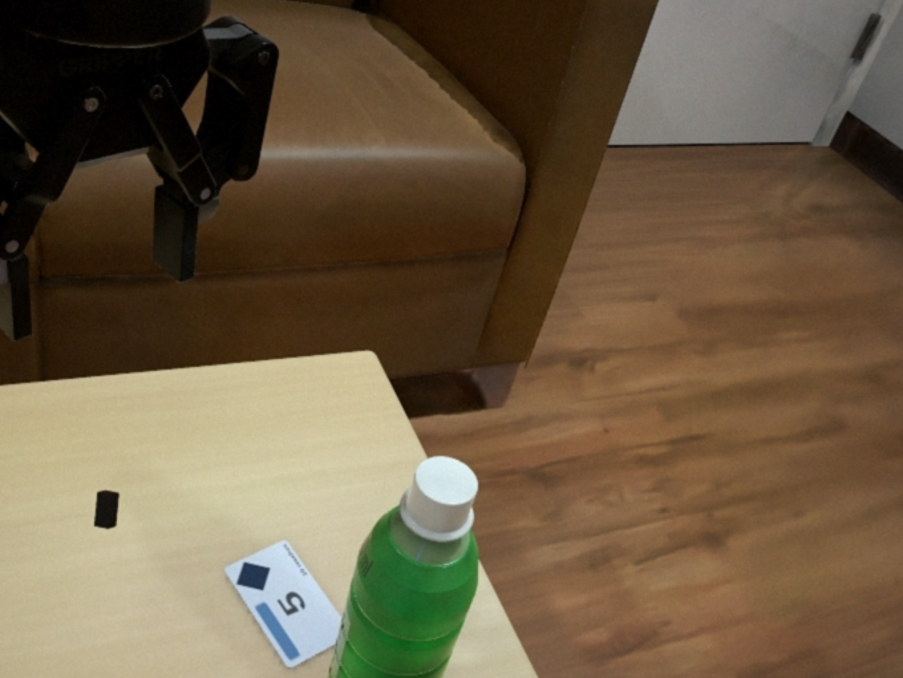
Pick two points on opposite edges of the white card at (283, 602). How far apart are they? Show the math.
Physical size ≈ 4.9 cm
Endpoints: (256, 621), (316, 582)
Size in the image = √((316 − 256)² + (621 − 582)²) = 72 px
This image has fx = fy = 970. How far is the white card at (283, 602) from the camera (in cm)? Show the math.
Distance = focal length × physical size ÷ size in the image = 970 × 4.9 ÷ 72 = 66.0 cm
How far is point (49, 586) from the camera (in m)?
0.60
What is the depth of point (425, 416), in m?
1.45
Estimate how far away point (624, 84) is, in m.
1.16
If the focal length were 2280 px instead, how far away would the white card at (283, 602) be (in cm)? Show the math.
Distance = focal length × physical size ÷ size in the image = 2280 × 4.9 ÷ 72 = 155.2 cm
